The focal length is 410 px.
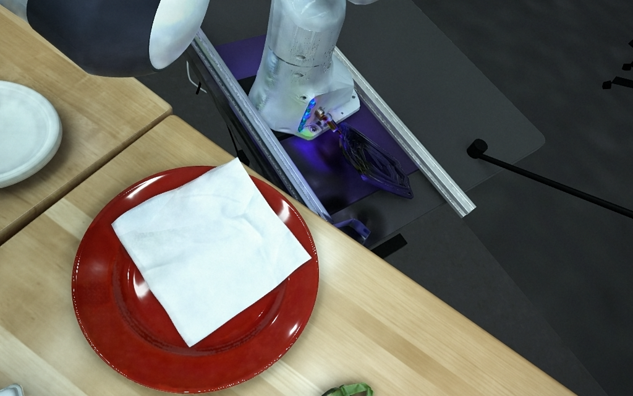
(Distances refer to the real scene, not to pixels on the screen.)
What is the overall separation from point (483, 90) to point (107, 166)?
86.7 cm

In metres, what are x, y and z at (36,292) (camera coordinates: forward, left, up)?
(0.418, 0.287, -0.097)

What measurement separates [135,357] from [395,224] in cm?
48.3

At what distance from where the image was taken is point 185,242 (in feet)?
1.560

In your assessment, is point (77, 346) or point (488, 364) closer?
point (77, 346)

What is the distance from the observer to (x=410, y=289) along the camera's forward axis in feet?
1.720

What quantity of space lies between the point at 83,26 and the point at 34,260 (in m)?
0.343

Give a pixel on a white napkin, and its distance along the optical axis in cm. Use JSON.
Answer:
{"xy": [216, 243], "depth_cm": 48.2}

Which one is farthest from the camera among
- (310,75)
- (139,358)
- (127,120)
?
(310,75)

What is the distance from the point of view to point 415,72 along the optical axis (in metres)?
0.974

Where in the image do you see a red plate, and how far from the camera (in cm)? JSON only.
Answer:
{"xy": [229, 360], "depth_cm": 41.3}

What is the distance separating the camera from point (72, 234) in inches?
17.94

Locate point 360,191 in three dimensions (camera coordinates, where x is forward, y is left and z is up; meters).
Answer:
(0.743, -0.080, 0.012)

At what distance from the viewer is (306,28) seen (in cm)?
57.0

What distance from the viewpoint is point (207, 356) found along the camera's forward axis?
1.355 feet

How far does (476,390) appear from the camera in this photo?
18.87 inches

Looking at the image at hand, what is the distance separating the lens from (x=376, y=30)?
1023 millimetres

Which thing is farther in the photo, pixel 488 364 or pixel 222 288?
pixel 488 364
